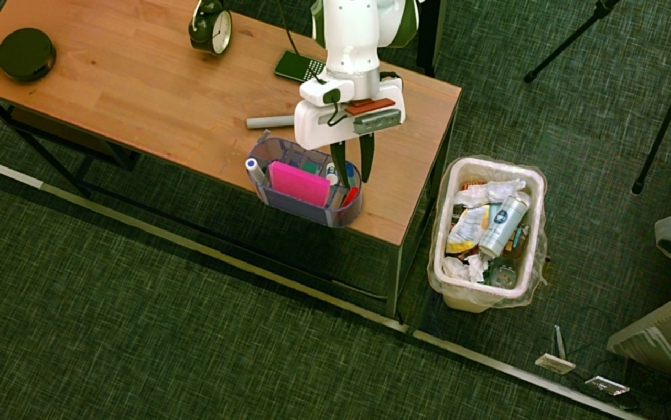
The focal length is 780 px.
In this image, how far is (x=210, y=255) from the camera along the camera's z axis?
2279 millimetres

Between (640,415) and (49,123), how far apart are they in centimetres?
168.0

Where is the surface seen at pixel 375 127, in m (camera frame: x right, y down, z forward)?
(0.065, -0.134, 1.276)

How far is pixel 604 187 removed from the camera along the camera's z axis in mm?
2293

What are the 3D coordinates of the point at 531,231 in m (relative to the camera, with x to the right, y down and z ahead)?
(0.467, 0.052, 1.866)

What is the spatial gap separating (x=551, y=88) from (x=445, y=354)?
880mm

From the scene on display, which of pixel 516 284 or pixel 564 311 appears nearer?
pixel 516 284

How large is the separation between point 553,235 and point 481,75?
1.805 feet

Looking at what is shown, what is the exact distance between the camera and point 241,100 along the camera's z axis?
1.62 m

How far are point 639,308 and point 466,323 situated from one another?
479 millimetres

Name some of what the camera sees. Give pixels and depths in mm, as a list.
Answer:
- white crumpled paper [501,192]: 1931 mm
- can [506,217]: 1848 mm

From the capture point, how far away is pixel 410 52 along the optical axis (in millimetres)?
2468

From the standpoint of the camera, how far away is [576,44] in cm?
244.6

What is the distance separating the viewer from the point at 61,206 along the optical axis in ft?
7.75

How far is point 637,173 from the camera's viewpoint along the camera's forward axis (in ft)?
7.55

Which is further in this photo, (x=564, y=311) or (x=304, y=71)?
(x=564, y=311)

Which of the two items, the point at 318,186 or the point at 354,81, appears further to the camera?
the point at 318,186

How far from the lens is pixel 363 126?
1263 mm
